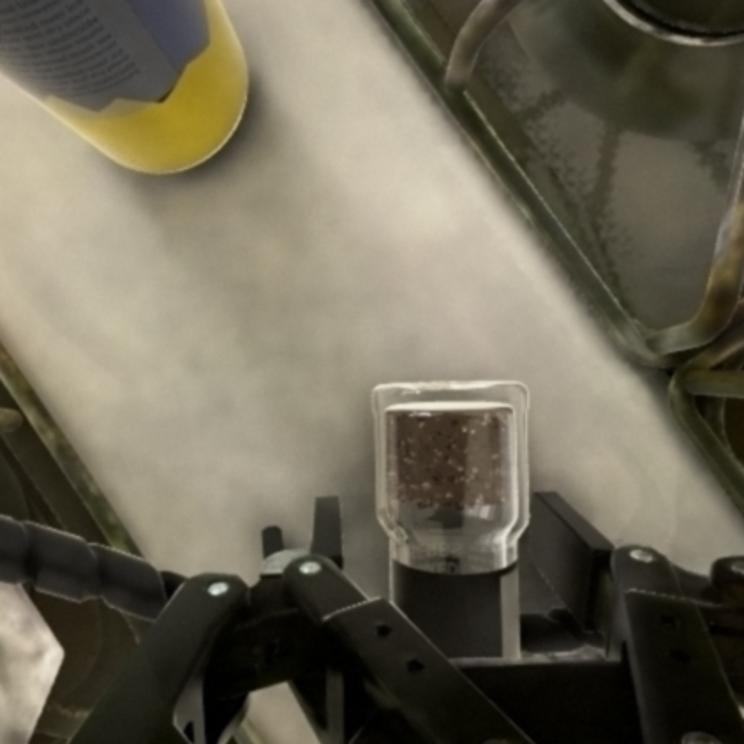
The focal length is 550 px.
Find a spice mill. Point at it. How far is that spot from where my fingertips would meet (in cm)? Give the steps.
Where the fingertips would meet: at (429, 517), depth ≈ 16.8 cm
Spice mill: at (466, 459), depth ≈ 13.3 cm
Forward = object depth - fingertip depth = 13.3 - 16.8 = -3.5 cm
Right of the fingertips ≈ 0.4 cm
Down from the fingertips ≈ -2.3 cm
Distance = √(forward² + right² + down²) = √((-3.5)² + 0.4² + (-2.3)²) = 4.2 cm
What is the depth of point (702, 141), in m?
0.191
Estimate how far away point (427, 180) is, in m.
0.176
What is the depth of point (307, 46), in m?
0.179
